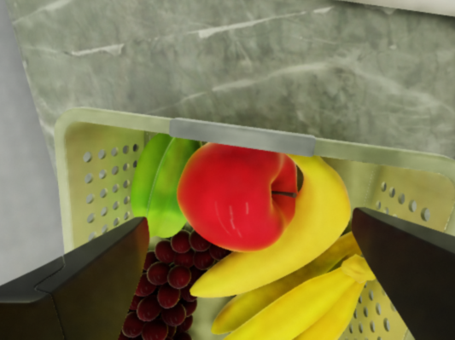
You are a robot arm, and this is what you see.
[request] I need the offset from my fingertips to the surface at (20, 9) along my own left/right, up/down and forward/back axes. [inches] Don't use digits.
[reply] seven inches left, four inches up, seven inches forward
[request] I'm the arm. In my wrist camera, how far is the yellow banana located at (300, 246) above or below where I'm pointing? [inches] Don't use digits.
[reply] two inches down
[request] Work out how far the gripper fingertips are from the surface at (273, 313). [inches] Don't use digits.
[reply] five inches
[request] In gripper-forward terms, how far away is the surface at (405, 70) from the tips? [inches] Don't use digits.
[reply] four inches
